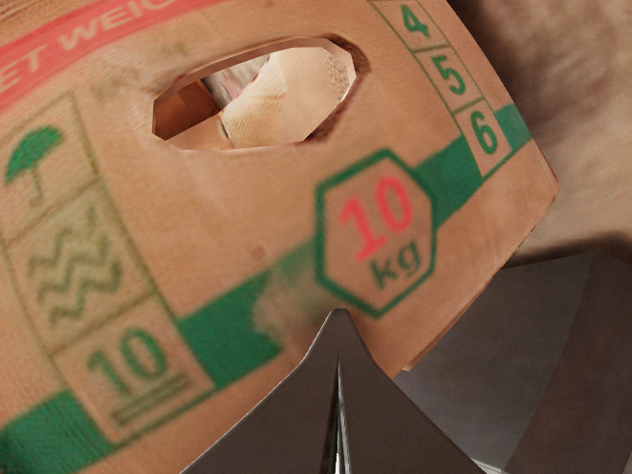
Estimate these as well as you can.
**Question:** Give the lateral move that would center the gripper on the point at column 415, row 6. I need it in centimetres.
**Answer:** Right 3.6 centimetres.

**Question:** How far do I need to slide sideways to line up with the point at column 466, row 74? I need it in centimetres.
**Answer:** Right 6.0 centimetres.

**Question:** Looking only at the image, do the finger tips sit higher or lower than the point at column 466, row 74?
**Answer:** Lower.

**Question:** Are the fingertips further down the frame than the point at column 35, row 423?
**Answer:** No.

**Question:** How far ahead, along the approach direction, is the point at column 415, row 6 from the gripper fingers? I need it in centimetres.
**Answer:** 10.8 centimetres.

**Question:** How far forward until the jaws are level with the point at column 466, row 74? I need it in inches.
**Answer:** 3.7 inches.

